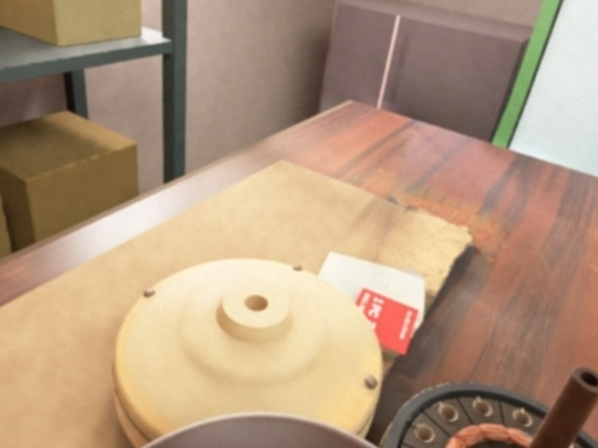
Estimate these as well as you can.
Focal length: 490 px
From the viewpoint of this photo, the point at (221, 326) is 12.5in away.
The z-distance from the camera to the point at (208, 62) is 54.4in.
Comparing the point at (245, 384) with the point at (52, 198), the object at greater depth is the point at (52, 198).
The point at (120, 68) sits 44.6in from the camera.
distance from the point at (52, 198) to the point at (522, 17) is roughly 57.9in
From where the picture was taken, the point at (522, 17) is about 60.9in away.
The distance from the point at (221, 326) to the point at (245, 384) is 1.6in.
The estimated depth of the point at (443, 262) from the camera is 20.6in.
